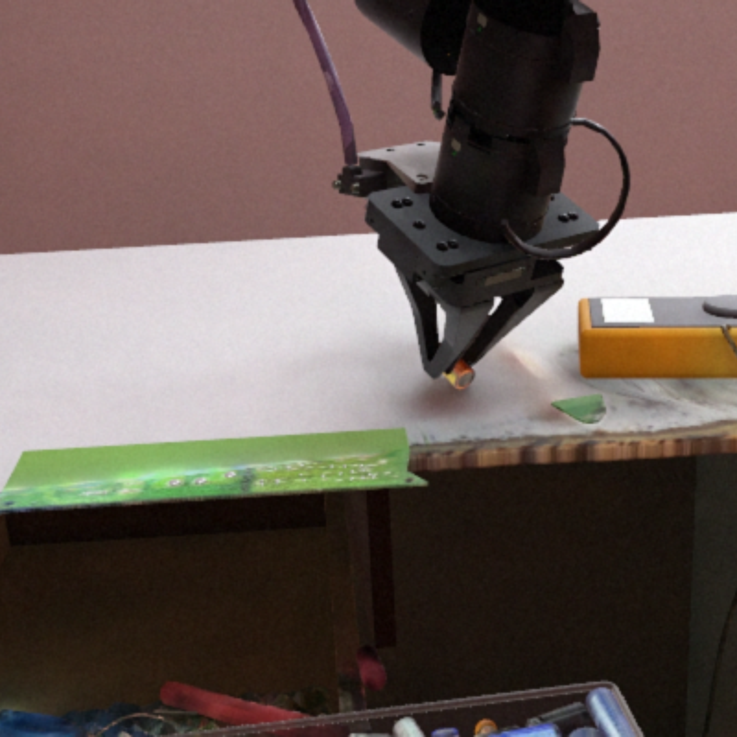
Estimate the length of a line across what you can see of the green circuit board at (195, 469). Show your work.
Real size ≈ 18.0 cm
Endpoints: (7, 482), (409, 456)
Size in the image = √((409 - 7)² + (482 - 456)²) = 403 px
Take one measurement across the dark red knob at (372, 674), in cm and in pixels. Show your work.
Real size ≈ 2.6 cm
Endpoints: (362, 646), (379, 690)
Size in the image = √((379 - 362)² + (690 - 646)²) = 47 px
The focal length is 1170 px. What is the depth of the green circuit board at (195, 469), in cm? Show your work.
Depth = focal length × real size / size in the image = 1170 × 18.0 / 403 = 52.3 cm
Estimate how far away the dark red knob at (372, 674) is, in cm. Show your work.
Depth = focal length × real size / size in the image = 1170 × 2.6 / 47 = 64.7 cm
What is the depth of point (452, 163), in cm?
53.8
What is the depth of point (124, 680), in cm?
71.5
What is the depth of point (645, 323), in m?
0.630
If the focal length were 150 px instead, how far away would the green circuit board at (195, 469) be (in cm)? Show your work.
Depth = focal length × real size / size in the image = 150 × 18.0 / 403 = 6.7 cm
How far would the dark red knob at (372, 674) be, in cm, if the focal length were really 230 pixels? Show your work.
Depth = focal length × real size / size in the image = 230 × 2.6 / 47 = 12.7 cm
